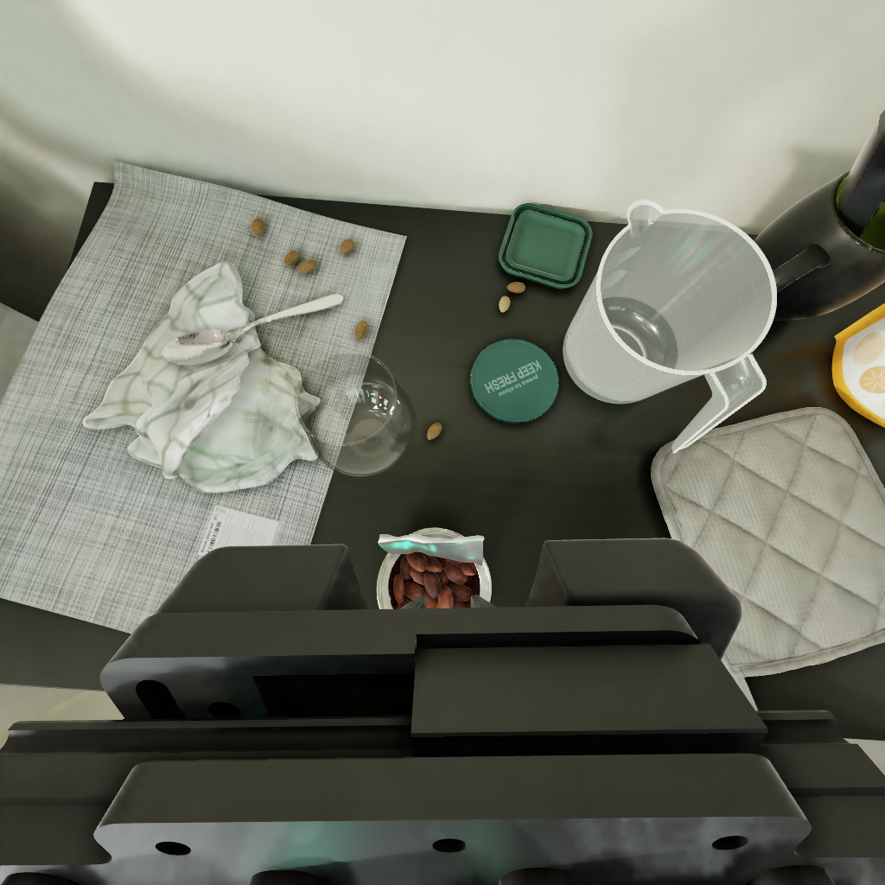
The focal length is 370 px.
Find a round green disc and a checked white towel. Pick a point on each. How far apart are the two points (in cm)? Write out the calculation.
Round green disc: at (519, 397), depth ≈ 37.0 cm
Checked white towel: at (245, 432), depth ≈ 35.7 cm
Difference in the image plane ≈ 26.7 cm
Depth difference = 37.0 - 35.7 = 1.3 cm
Distance = sqrt(difference in the image plane^2 + depth difference^2) = sqrt(26.7^2 + 1.3^2) = 26.7 cm
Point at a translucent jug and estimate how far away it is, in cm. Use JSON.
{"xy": [695, 266], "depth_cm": 31.9}
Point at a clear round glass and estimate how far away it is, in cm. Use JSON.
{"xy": [338, 404], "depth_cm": 34.9}
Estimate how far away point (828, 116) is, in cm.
31.5
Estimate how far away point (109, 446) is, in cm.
35.6
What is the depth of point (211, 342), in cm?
36.5
